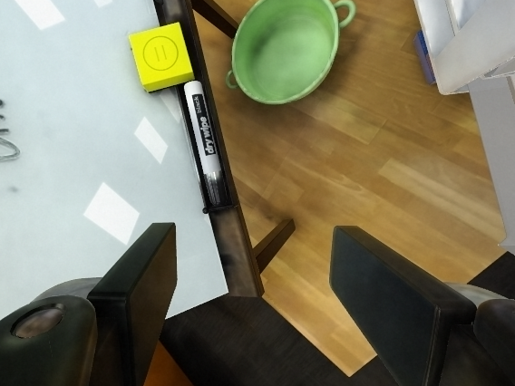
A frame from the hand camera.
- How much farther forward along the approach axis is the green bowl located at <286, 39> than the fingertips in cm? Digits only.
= 34
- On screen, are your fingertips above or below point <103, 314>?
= above
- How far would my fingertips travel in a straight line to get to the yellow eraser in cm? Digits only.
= 22
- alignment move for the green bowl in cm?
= 9 to the right; 19 up
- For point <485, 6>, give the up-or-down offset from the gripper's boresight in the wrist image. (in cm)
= 12 up
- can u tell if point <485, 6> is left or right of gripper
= right
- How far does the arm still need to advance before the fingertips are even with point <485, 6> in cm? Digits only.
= 8
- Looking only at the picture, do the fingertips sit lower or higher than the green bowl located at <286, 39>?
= lower
